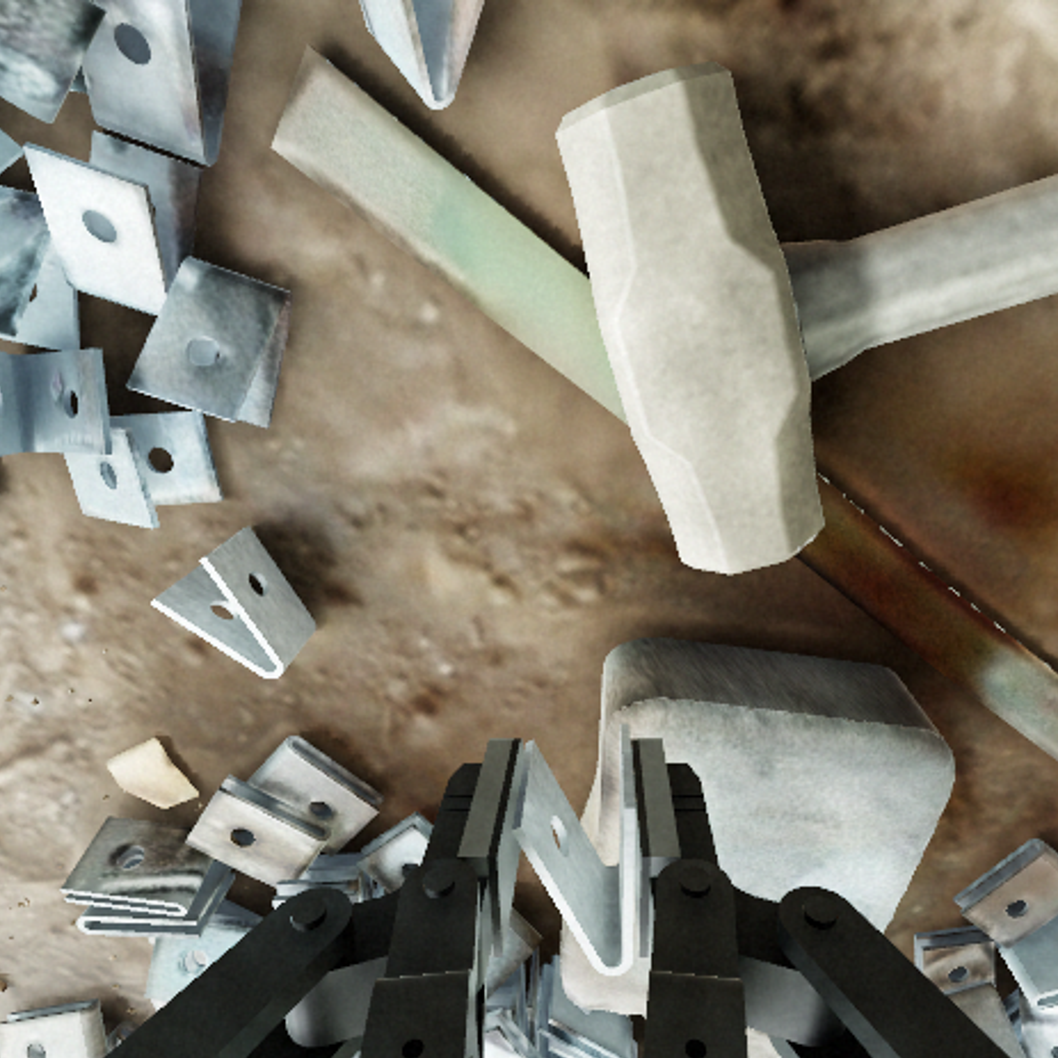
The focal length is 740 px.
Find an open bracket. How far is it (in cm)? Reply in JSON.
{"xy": [90, 231], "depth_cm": 19.5}
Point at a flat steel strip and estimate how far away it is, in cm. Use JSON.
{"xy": [318, 129], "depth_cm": 19.9}
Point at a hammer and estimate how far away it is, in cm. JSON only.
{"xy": [691, 391], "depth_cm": 17.8}
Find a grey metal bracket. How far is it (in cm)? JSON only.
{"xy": [597, 896], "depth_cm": 16.7}
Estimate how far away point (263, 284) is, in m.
0.21
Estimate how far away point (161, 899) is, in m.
0.26
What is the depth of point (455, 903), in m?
0.11
